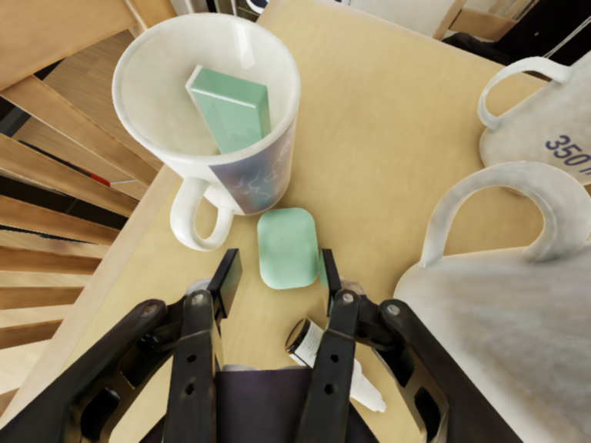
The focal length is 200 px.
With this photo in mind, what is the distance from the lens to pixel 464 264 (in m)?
0.105

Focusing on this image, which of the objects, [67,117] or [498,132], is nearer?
[67,117]

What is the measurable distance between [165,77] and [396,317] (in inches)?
6.25

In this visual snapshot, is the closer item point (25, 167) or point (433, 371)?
point (433, 371)

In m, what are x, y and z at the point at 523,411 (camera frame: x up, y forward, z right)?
(-0.063, 0.065, 0.076)

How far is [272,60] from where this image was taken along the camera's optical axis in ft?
0.325

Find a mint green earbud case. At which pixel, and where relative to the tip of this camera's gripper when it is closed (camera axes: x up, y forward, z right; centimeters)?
(290,240), offset (1.1, 0.2, 0.7)

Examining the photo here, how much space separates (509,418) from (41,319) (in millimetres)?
1374

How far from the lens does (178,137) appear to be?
0.121m

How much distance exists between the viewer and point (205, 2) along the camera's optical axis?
865 millimetres

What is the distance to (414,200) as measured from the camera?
0.179 meters

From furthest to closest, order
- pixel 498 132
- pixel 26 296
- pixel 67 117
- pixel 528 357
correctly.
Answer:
pixel 26 296 → pixel 498 132 → pixel 67 117 → pixel 528 357

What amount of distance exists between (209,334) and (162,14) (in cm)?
22.4

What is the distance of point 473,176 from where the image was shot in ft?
0.279

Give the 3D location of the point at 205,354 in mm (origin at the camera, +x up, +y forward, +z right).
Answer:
(-43, 64, -30)

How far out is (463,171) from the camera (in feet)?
0.621

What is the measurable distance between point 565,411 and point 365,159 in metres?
0.172

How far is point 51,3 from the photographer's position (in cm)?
11.7
